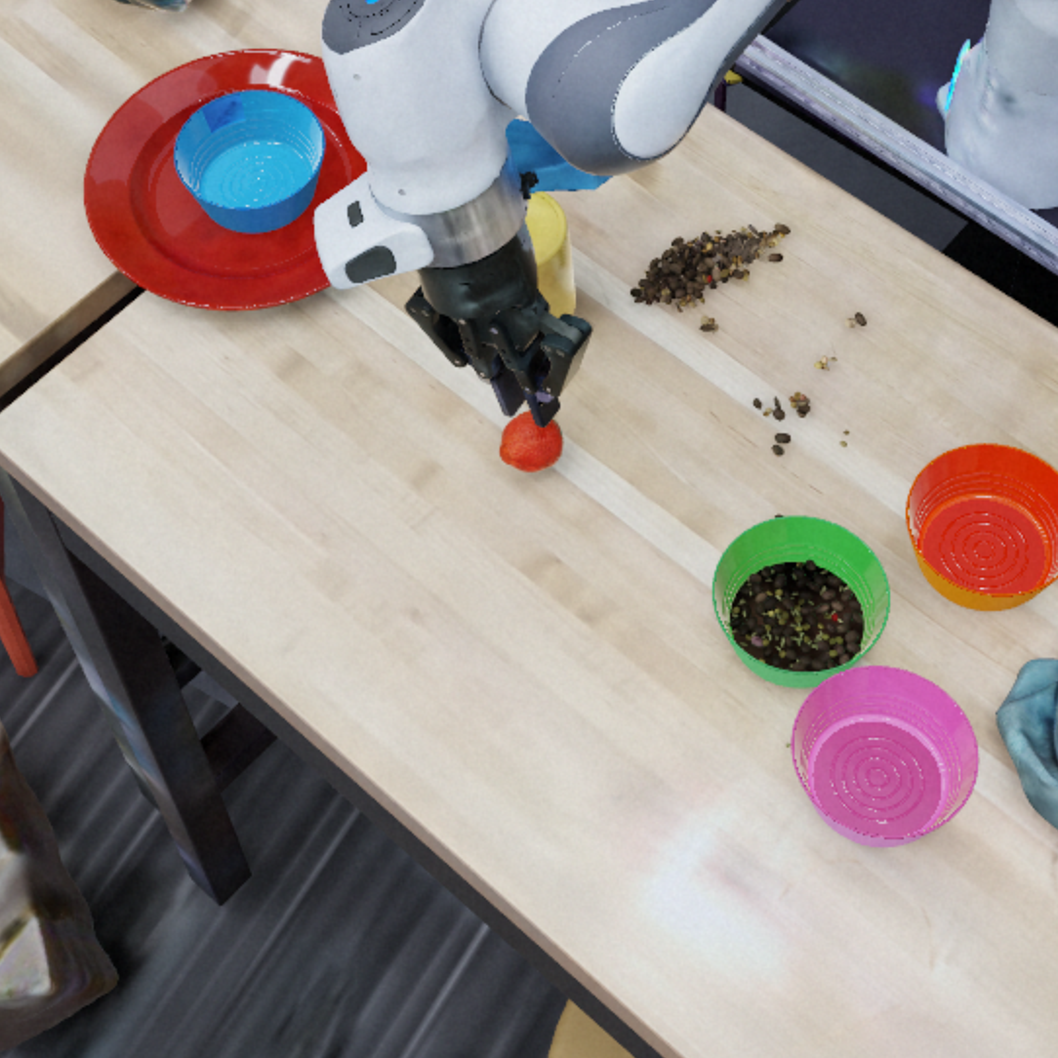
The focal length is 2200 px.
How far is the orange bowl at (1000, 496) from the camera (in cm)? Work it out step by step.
Physical span ≈ 11.9 cm
Opposite edges: (956, 449), (1031, 599)
Span in pixels = √((1031 − 956)² + (599 − 449)²) = 168 px
Depth = focal length × physical span ÷ span in pixels = 2200 × 11.9 ÷ 168 = 155.8 cm
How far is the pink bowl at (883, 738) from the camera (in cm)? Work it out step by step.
Physical span ≈ 11.9 cm
Opposite edges: (844, 671), (926, 835)
Span in pixels = √((926 − 844)² + (835 − 671)²) = 183 px
Depth = focal length × physical span ÷ span in pixels = 2200 × 11.9 ÷ 183 = 143.1 cm
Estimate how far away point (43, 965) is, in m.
2.191
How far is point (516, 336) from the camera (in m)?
1.394
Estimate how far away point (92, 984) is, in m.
2.282
